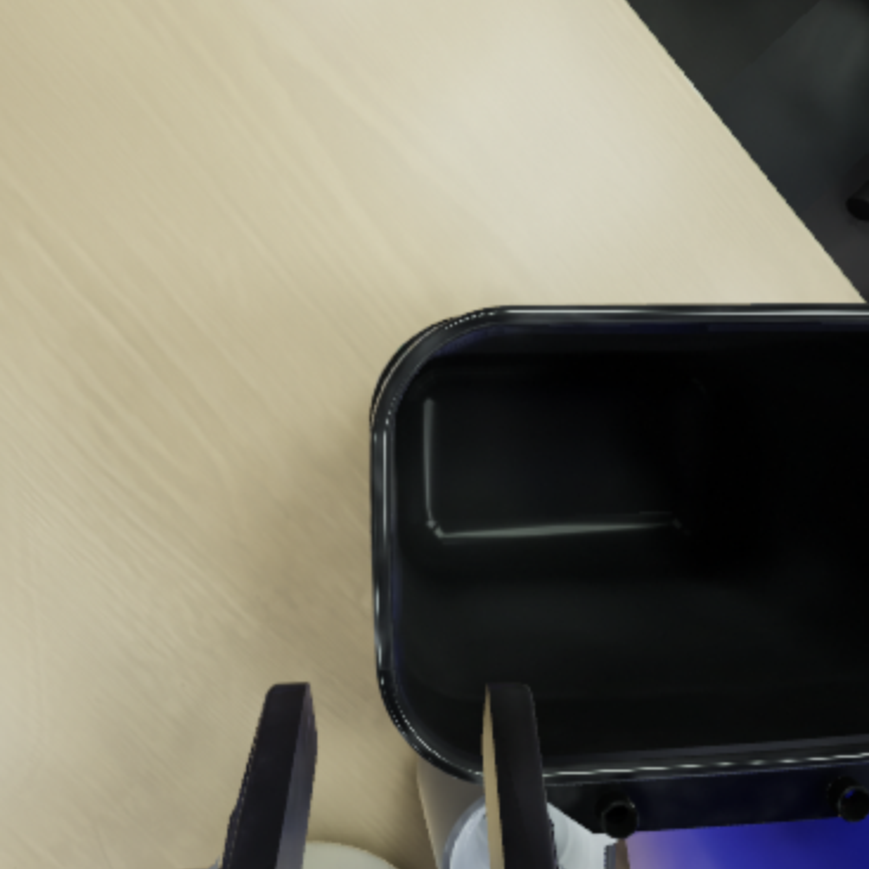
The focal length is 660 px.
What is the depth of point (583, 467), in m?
0.337
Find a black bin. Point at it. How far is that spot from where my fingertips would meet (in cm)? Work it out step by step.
Where the fingertips would meet: pixel (399, 711), depth: about 11.5 cm
Black bin: pixel (725, 526), depth: about 33.1 cm
Ahead = object depth - fingertip depth = 33.1 - 11.5 = 21.6 cm
Right of the fingertips: about 15.5 cm
Down from the fingertips: about 0.9 cm
Straight-line distance = sqrt(ahead^2 + right^2 + down^2) = sqrt(21.6^2 + 15.5^2 + 0.9^2) = 26.6 cm
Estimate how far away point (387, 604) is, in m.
0.168
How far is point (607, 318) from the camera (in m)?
0.169
